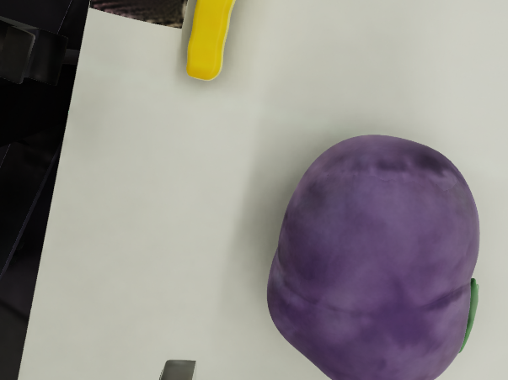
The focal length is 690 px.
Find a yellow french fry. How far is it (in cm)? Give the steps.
Position in the image: (208, 18)
Edges: (193, 22), (228, 30)
Size in pixels = sqrt((228 - 193)**2 + (30 - 22)**2) = 36 px
Physical size ~ 1.3 cm
Depth = focal length * physical size / size in pixels = 690 * 1.3 / 36 = 24.9 cm
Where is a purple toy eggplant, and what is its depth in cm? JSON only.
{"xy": [370, 216], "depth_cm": 19.9}
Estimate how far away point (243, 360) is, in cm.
27.9
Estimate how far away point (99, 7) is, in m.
0.25
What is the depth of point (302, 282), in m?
0.22
